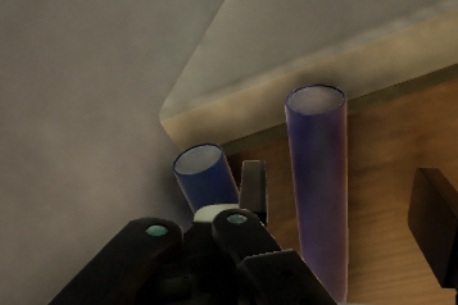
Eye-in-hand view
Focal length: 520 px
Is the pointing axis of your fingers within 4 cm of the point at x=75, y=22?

no

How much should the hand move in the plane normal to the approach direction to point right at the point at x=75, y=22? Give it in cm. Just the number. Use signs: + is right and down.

-8.4, -5.1

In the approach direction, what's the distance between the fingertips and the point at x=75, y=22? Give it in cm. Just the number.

1.8

